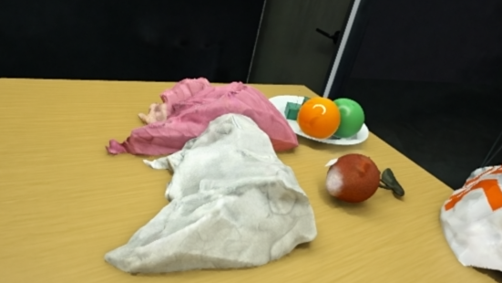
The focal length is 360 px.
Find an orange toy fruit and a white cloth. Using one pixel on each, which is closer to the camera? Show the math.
Orange toy fruit: pixel (320, 117), depth ≈ 64.1 cm
White cloth: pixel (230, 198), depth ≈ 38.8 cm
Comparison: 38.8 < 64.1
Closer to the camera: white cloth
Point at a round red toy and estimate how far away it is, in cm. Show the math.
Position in the image: (359, 187)
Edge pixels: (359, 154), (366, 199)
Size in pixels = √((366 − 359)² + (199 − 154)²) = 46 px
Physical size ≈ 6.6 cm
Depth = focal length × physical size ÷ size in pixels = 360 × 6.6 ÷ 46 = 51.7 cm
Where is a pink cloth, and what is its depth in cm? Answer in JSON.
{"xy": [160, 137], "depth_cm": 51.2}
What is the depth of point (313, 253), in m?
0.426
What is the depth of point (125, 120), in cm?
58.1
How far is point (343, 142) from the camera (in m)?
0.680
